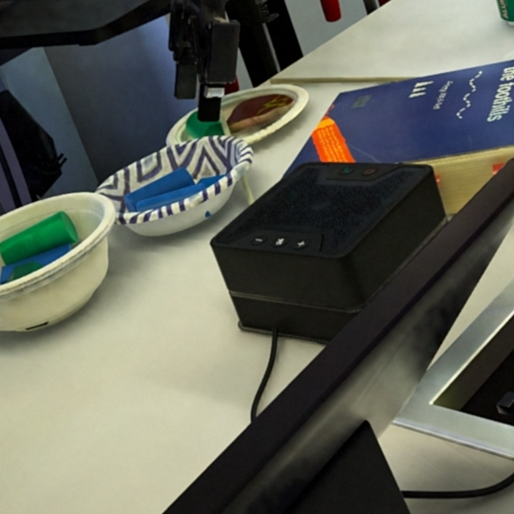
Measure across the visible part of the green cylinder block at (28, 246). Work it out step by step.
Actual size: about 6.5 cm
Opposite edges: (2, 260), (73, 224)
Size in pixels = sqrt((73 - 2)^2 + (260 - 224)^2) = 80 px
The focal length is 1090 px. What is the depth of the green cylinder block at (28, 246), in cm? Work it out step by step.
Distance = focal length * actual size / size in pixels = 1090 * 6.5 / 80 = 88.6 cm
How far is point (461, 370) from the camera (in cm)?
63.4
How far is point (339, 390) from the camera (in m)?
0.343
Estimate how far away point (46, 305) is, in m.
0.830
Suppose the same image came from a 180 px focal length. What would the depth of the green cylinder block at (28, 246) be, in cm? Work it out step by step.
Distance = focal length * actual size / size in pixels = 180 * 6.5 / 80 = 14.6 cm
